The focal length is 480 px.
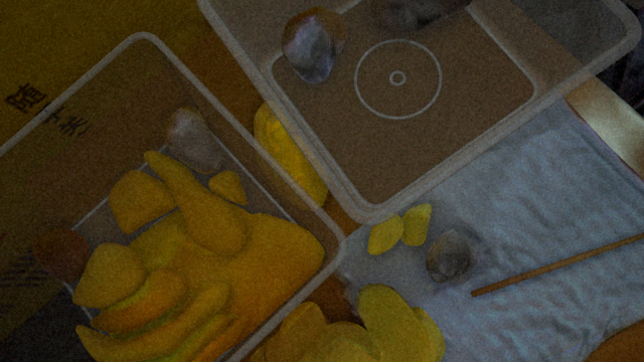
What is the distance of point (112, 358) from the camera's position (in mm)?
484

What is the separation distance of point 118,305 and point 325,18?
397mm

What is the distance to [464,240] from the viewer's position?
0.489m

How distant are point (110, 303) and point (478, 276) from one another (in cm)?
39.8

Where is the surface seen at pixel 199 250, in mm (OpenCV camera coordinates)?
(-136, 78, 531)

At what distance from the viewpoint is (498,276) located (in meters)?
0.505

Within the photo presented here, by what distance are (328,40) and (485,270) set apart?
1.025ft

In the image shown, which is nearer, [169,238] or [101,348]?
[101,348]

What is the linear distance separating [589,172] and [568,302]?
142 millimetres

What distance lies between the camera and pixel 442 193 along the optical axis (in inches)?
20.84

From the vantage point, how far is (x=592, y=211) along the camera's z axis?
0.510 metres

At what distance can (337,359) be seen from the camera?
0.486 meters

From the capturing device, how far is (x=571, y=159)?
52.4 centimetres

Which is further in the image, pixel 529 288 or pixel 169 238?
pixel 169 238

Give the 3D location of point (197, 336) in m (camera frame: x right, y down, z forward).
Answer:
(-0.128, 0.161, 0.493)

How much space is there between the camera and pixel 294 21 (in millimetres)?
555

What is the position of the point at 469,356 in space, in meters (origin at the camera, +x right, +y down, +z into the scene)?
(0.151, 0.179, 0.488)

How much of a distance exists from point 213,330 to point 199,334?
1.5 cm

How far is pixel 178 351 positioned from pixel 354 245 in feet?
0.701

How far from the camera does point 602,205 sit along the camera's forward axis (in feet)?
1.675

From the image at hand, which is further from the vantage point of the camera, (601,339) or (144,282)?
(144,282)
